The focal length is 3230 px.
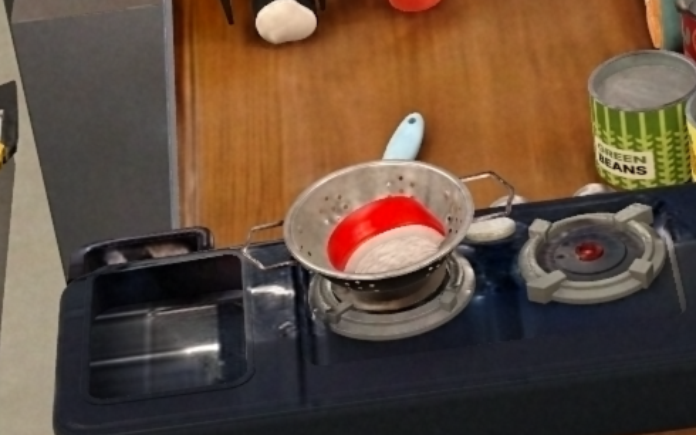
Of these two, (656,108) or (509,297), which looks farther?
(656,108)

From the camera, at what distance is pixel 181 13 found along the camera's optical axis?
2.035 meters

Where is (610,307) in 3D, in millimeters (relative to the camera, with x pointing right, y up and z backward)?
(133, -46, -1639)

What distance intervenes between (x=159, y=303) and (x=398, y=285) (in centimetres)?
16.8

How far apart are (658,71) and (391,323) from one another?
26.8 centimetres

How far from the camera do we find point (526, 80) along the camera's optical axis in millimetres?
1912

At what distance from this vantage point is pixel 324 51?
1.971m

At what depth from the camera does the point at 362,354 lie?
163.4 centimetres

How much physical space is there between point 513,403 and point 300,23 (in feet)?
1.460

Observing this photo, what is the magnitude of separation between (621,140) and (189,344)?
0.271 metres

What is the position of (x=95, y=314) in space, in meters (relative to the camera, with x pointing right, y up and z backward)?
(-0.135, -0.052, -1.733)

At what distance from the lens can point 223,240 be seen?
1.812 metres

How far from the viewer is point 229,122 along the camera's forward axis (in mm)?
1917

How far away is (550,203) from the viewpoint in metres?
1.717

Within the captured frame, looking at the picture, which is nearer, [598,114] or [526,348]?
[526,348]

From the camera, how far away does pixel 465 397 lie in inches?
62.88

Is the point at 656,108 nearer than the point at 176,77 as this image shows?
Yes
